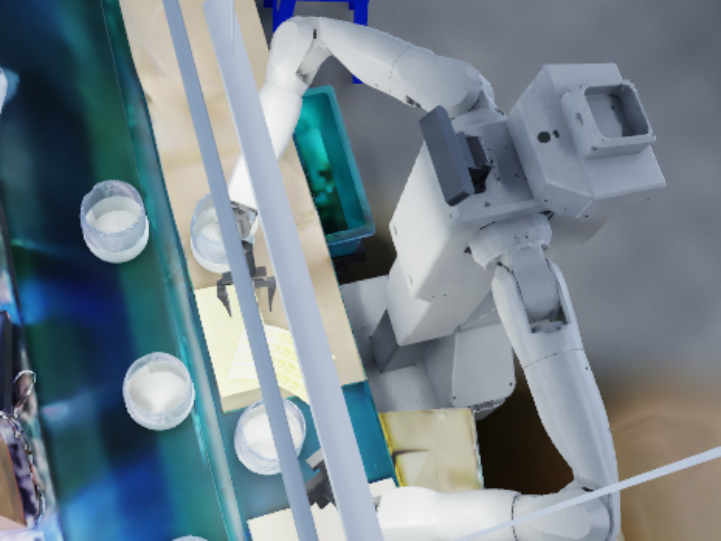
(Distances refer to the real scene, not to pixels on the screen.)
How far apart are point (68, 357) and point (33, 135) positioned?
63.6 centimetres

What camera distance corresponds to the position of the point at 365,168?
132.11 inches

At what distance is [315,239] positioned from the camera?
241.5cm

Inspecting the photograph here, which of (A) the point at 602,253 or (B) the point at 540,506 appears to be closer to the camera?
(B) the point at 540,506

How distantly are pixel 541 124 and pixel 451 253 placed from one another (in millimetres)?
310

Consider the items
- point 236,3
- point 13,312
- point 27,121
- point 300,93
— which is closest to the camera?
point 300,93

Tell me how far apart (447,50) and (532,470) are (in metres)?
1.640

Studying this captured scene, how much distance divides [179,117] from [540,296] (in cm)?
125.3

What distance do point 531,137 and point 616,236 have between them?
1.873 meters

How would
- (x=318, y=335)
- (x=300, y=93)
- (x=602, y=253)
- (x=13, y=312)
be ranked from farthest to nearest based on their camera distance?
(x=602, y=253) > (x=13, y=312) > (x=300, y=93) > (x=318, y=335)

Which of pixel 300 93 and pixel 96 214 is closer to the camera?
pixel 300 93

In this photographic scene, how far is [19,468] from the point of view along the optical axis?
82.95 inches

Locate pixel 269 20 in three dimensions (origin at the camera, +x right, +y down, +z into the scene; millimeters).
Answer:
(-355, -967, 3532)

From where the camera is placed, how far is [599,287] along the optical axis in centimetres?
330.8

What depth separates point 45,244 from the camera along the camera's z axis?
2.317 metres

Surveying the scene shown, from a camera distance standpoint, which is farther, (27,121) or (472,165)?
(27,121)

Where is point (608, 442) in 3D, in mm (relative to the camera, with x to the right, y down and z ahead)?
(434, 302, 1607)

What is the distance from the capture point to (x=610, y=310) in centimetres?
328.0

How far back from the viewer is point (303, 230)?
242.0 cm

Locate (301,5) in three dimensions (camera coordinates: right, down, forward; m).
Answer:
(-0.232, -1.038, 3.578)

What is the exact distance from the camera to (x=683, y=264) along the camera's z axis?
3388mm

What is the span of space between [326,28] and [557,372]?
2.979 ft

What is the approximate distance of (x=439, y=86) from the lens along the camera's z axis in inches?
72.22
